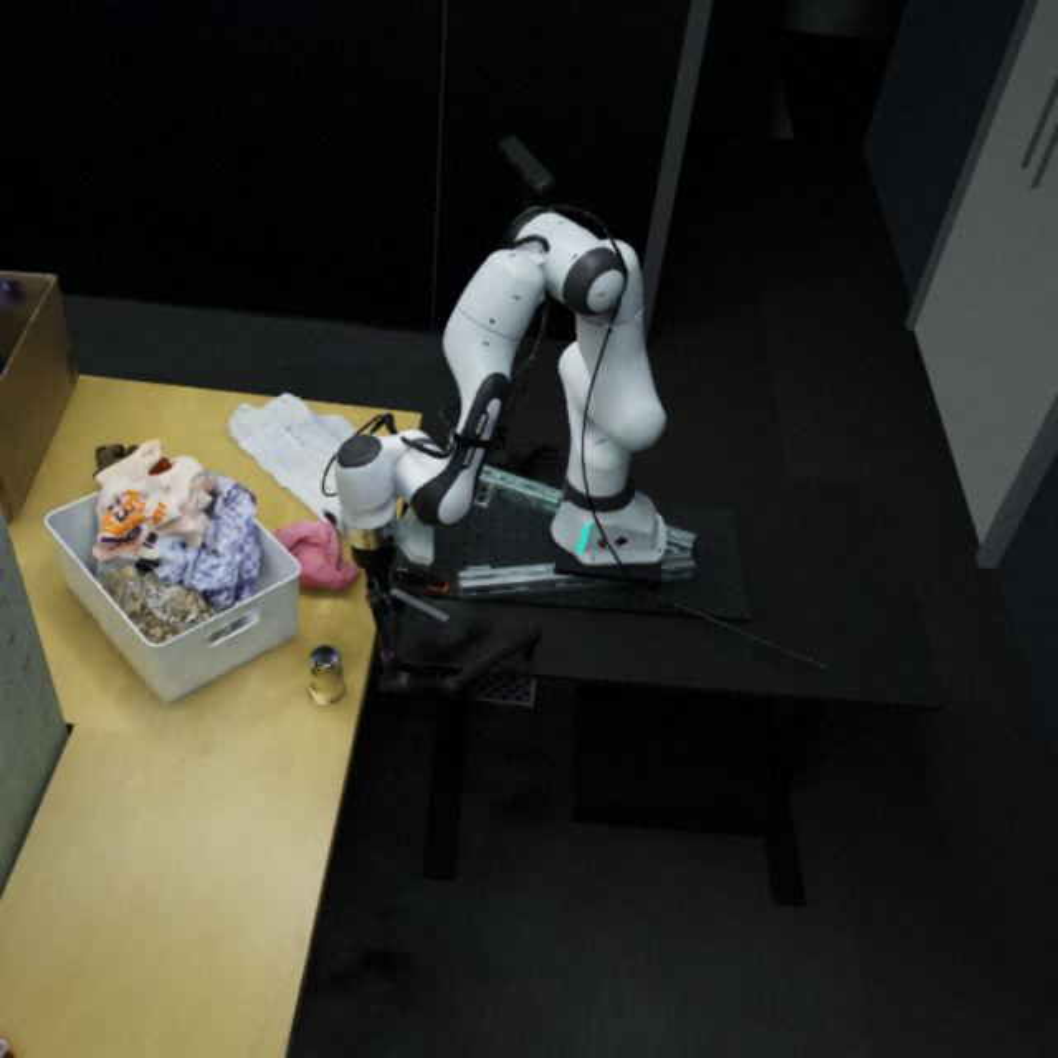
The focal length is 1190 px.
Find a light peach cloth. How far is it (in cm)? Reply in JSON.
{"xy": [181, 498], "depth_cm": 204.7}
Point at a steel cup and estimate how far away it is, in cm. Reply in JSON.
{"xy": [333, 681], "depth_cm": 199.1}
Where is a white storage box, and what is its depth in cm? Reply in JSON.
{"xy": [271, 629], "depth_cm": 205.7}
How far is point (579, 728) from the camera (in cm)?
279.0
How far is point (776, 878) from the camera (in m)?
2.662
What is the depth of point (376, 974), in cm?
244.6
